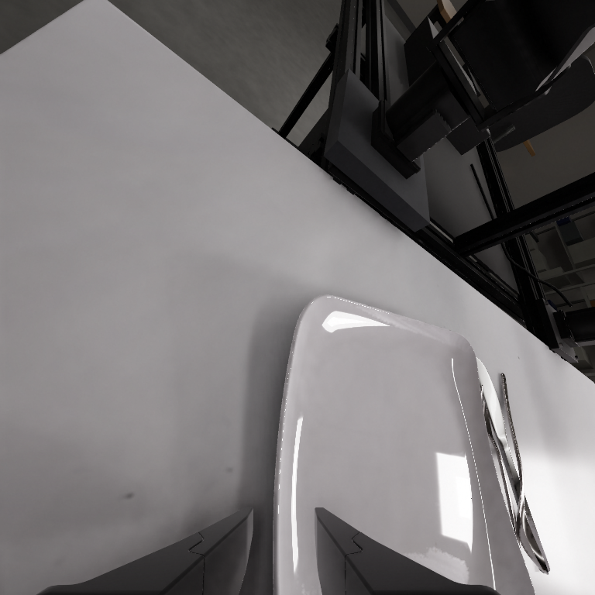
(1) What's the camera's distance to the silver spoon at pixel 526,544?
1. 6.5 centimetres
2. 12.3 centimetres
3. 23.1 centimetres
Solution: 3
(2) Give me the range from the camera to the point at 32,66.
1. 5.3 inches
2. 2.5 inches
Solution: 1
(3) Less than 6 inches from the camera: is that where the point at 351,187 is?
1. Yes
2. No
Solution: 2
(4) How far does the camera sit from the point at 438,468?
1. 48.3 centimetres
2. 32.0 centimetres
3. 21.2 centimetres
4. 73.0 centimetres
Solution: 3
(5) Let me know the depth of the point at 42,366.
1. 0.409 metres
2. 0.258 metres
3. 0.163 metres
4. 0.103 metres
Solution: 4
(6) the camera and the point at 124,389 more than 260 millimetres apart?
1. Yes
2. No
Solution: 2
